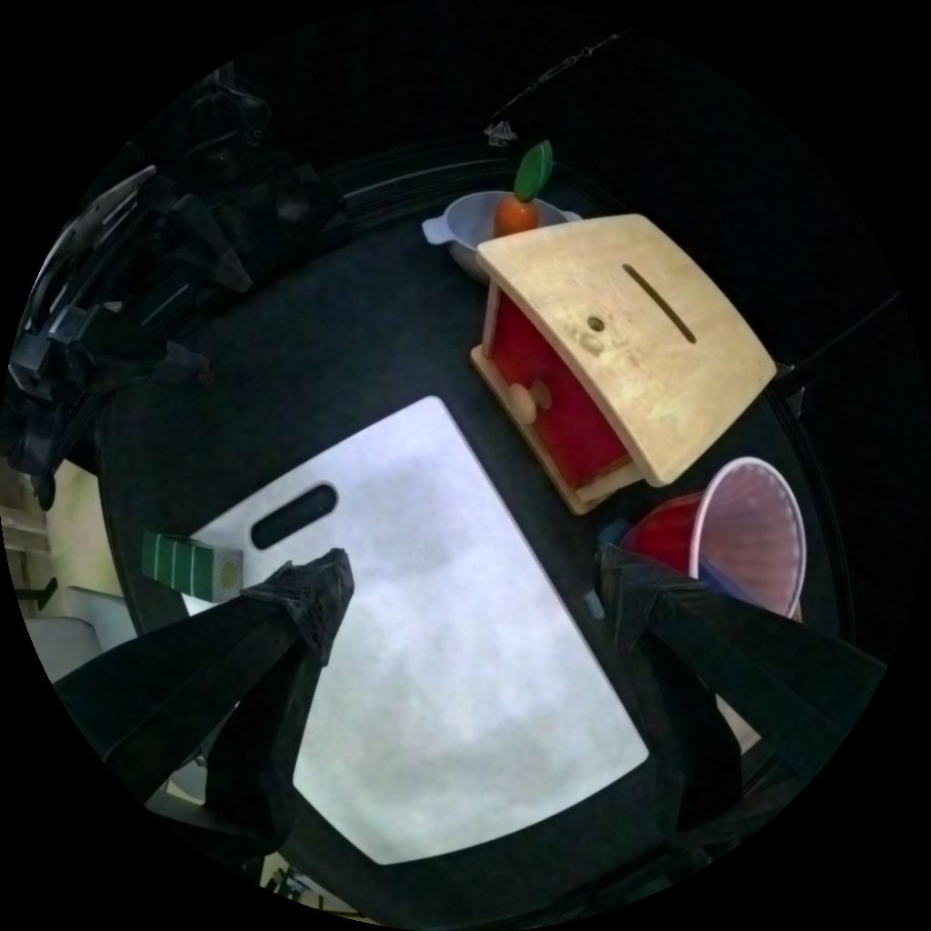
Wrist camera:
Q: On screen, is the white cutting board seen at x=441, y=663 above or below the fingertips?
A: below
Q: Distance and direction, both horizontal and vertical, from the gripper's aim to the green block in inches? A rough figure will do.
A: left 9 / down 3
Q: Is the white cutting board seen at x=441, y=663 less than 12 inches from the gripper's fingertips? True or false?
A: true
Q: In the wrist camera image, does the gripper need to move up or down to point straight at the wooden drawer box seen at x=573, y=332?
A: up
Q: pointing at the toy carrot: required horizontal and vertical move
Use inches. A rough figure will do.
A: right 2 / up 7
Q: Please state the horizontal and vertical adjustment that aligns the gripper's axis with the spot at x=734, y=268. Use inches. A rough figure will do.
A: right 12 / up 6
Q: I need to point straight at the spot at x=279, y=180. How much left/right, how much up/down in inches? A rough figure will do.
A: left 7 / up 9
